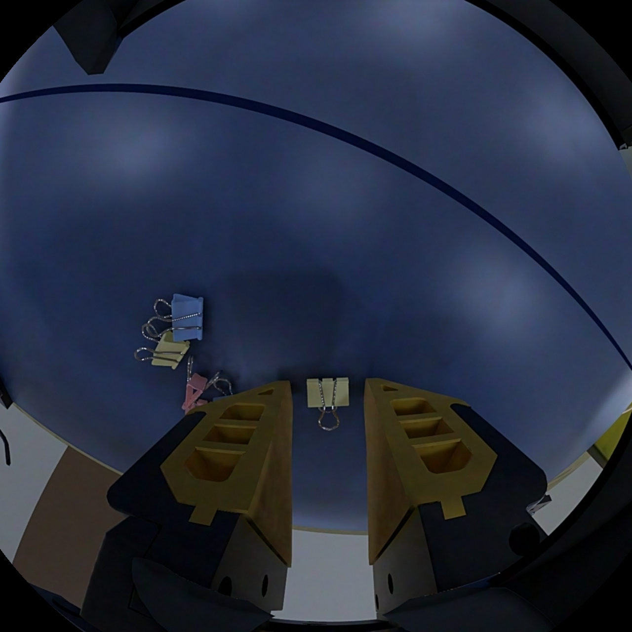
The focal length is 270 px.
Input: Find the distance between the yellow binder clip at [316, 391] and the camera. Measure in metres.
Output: 0.092 m
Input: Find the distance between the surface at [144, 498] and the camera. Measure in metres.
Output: 0.031 m
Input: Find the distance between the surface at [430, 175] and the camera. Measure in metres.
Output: 0.061 m
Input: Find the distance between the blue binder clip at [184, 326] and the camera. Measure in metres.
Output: 0.078 m
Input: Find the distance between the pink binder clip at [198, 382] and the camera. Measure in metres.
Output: 0.089 m
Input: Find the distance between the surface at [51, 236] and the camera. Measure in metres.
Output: 0.066 m
